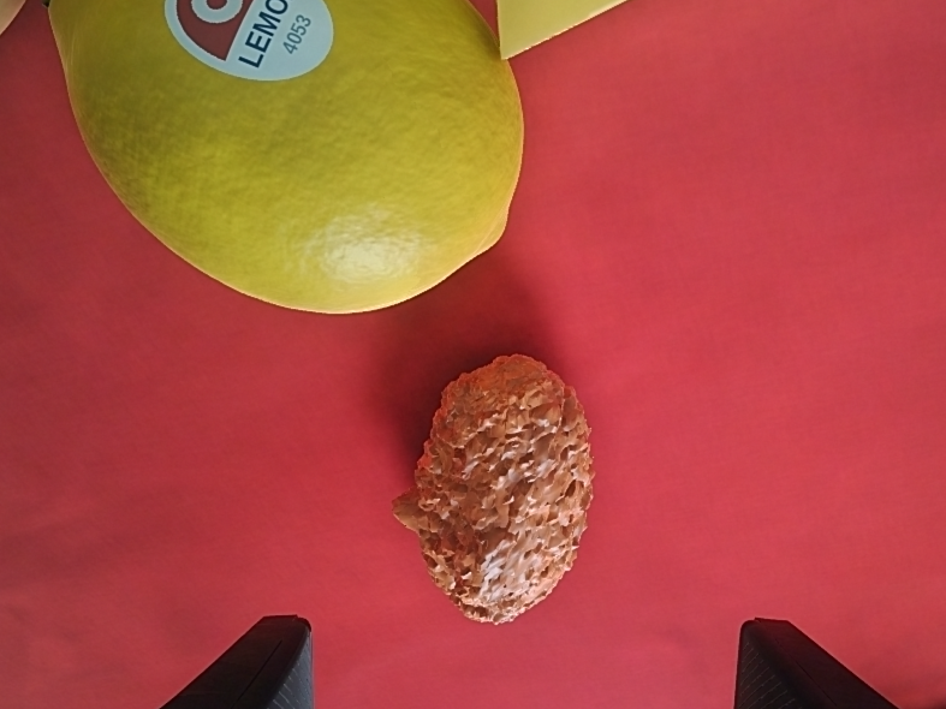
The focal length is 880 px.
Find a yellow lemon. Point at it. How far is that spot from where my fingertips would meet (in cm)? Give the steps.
Where the fingertips would meet: pixel (524, 681), depth ≈ 12.1 cm
Yellow lemon: pixel (248, 22), depth ≈ 10.2 cm
Forward = object depth - fingertip depth = 10.2 - 12.1 = -1.9 cm
Right of the fingertips ≈ -3.3 cm
Down from the fingertips ≈ -8.4 cm
Distance = √(forward² + right² + down²) = √((-1.9)² + (-3.3)² + (-8.4)²) = 9.2 cm
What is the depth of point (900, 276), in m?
0.17
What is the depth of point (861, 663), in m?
0.24
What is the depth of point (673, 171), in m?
0.16
